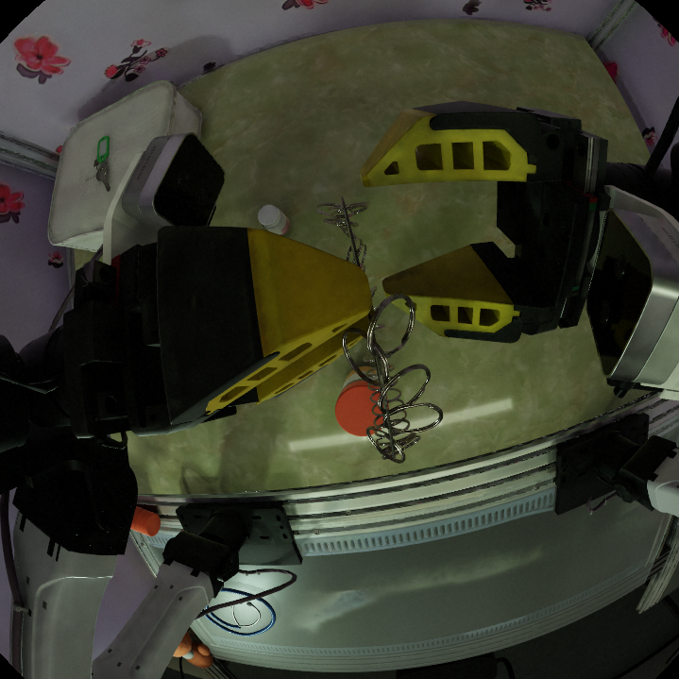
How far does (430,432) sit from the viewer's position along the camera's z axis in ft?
1.280

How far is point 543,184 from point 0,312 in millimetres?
707

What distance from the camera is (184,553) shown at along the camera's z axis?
0.929ft

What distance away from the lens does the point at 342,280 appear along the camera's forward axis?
0.090 metres

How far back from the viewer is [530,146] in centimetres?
7.7

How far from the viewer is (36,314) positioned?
0.400m

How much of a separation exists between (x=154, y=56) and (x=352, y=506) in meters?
0.798

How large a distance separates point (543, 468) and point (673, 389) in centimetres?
41.2

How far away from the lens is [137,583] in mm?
440

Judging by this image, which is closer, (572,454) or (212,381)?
(212,381)

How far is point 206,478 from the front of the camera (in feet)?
1.425

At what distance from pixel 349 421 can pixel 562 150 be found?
0.869 feet

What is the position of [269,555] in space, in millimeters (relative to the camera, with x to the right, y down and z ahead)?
(-114, 351, 419)

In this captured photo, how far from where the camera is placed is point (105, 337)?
3.10 inches

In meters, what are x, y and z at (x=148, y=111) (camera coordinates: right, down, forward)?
(-0.268, -0.323, 0.304)

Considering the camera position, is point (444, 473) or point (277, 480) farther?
point (277, 480)

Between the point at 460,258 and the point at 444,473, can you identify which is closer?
the point at 460,258
